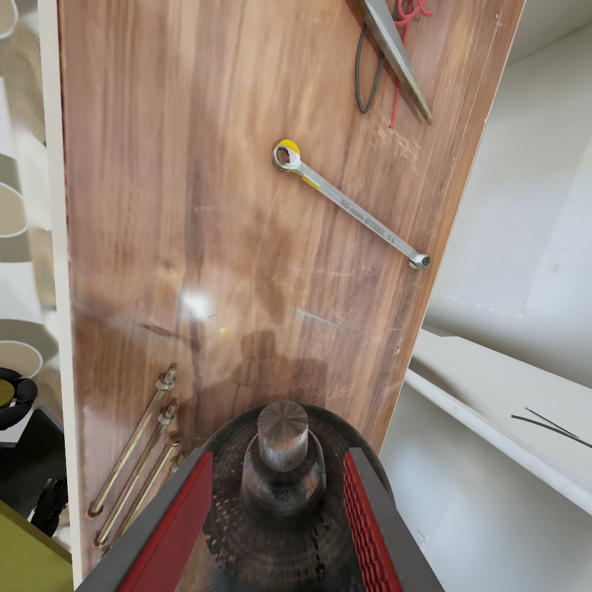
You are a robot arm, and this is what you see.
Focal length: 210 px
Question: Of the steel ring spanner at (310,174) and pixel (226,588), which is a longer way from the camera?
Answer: steel ring spanner at (310,174)

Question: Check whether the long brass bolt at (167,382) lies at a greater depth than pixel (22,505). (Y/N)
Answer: N

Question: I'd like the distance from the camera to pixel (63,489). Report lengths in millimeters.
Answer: 427

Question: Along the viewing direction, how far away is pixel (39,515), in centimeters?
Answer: 39.8

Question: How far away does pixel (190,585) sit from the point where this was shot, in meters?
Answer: 0.091

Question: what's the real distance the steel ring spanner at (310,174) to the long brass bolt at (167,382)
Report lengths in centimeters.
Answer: 17.0

